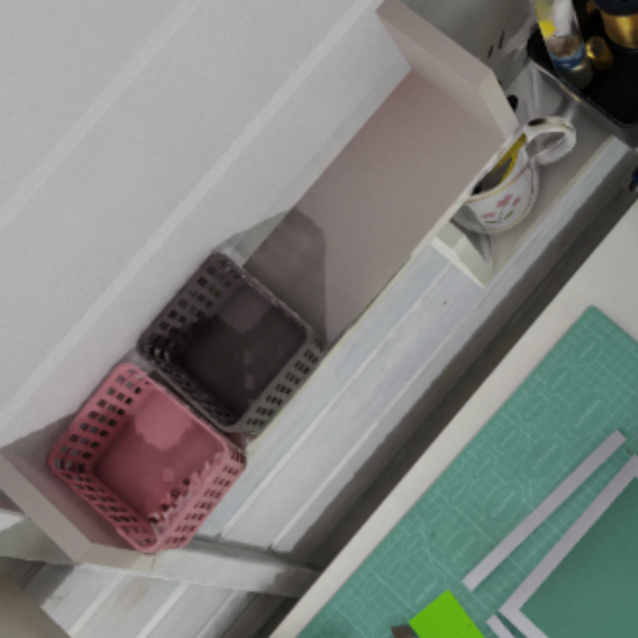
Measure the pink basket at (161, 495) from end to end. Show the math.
Real size ≈ 11.2 cm
Edge pixels: (80, 411), (209, 514)
Size in pixels = √((209 - 80)² + (514 - 411)²) = 165 px
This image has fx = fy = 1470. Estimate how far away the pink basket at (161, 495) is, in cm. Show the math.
Depth = focal length × real size / size in pixels = 1470 × 11.2 / 165 = 99.8 cm
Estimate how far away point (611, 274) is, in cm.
146.8
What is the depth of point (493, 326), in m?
1.61
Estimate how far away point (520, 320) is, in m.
1.67
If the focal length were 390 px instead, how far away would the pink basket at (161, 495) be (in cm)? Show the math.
Depth = focal length × real size / size in pixels = 390 × 11.2 / 165 = 26.5 cm
